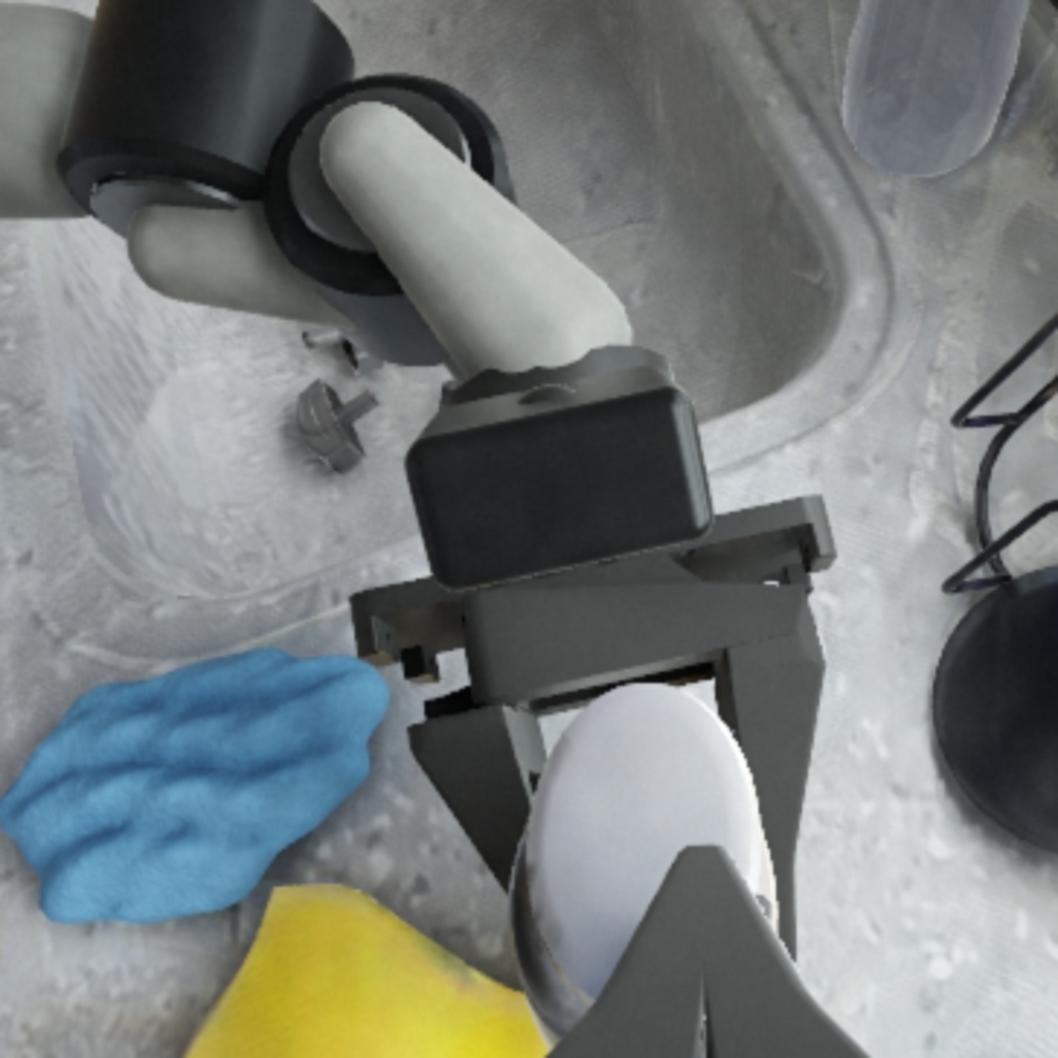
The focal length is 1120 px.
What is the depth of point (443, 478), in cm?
15.5
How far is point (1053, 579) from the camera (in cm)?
36.6
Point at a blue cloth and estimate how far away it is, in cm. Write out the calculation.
Position in the image: (187, 754)
Edge pixels: (9, 834), (365, 747)
Span in the image = √((365 − 9)² + (834 − 747)²) = 366 px
Real span ≈ 11.2 cm
Depth = focal length × real span ÷ span in the image = 1120 × 11.2 ÷ 366 = 34.3 cm
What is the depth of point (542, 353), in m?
0.243
